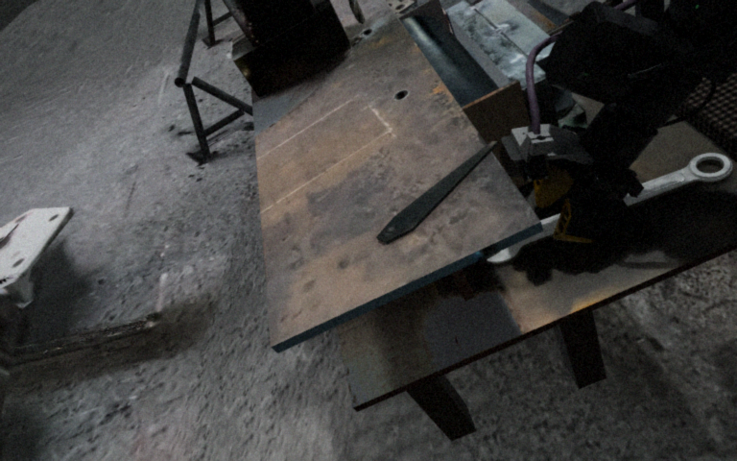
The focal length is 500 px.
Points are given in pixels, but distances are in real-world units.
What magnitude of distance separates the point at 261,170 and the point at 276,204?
79 millimetres

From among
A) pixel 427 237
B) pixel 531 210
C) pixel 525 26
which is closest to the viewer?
pixel 531 210

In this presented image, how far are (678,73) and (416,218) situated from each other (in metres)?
0.257

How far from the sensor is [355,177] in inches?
20.86

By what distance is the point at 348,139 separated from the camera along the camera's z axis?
0.580 meters

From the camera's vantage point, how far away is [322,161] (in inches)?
22.57

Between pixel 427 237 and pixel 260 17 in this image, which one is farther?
pixel 260 17

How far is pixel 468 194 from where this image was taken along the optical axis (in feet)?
1.461

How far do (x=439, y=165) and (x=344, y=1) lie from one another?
500 mm

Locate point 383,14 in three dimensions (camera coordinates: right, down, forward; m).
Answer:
(0.022, -0.324, 0.751)

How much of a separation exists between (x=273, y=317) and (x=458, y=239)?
0.589 ft

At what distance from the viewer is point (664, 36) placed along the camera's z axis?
422 millimetres

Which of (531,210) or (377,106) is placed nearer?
(531,210)

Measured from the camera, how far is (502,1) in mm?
718

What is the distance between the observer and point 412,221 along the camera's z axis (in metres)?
0.447

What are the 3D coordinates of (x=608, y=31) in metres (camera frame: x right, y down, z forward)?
(0.196, -0.163, 0.407)

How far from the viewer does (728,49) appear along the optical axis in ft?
1.261
